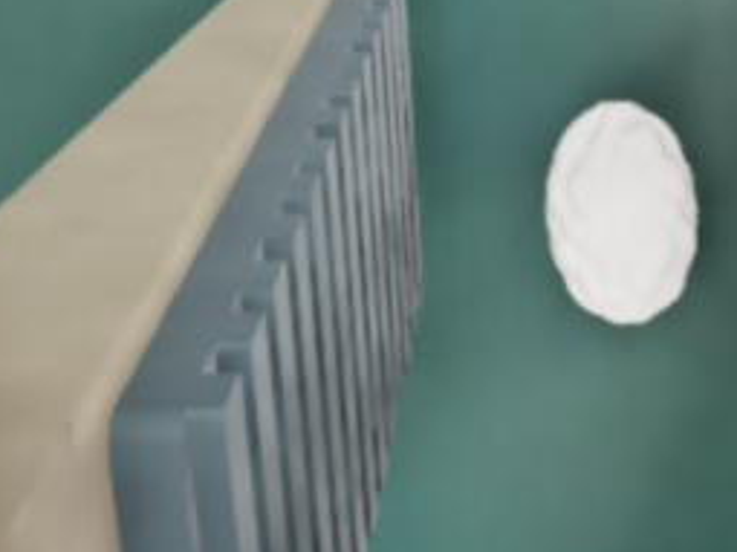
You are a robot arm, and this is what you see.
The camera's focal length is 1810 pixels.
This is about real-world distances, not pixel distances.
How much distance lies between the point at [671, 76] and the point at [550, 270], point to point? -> ~1.5 centimeters
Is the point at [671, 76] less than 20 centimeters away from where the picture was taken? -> Yes.
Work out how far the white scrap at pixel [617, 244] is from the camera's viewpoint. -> Roughly 11.0 centimeters from the viewpoint.
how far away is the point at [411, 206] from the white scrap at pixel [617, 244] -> The distance is about 1.7 centimeters.
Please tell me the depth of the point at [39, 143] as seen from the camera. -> The camera is 11.6 centimeters from the point at [39, 143].
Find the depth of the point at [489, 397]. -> The depth is 11.8 centimeters.
